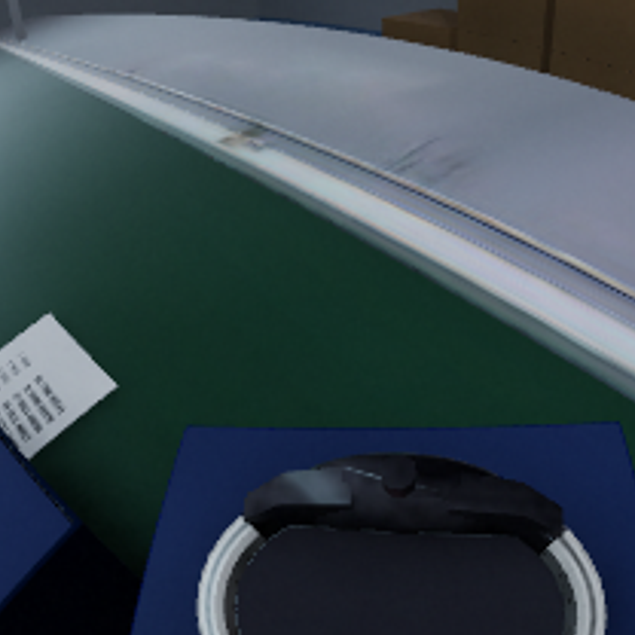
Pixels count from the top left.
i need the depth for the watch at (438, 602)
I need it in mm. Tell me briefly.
Maybe 82 mm.
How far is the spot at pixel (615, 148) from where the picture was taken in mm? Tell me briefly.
About 431 mm.
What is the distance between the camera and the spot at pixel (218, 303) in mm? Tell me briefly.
About 327 mm from the camera.
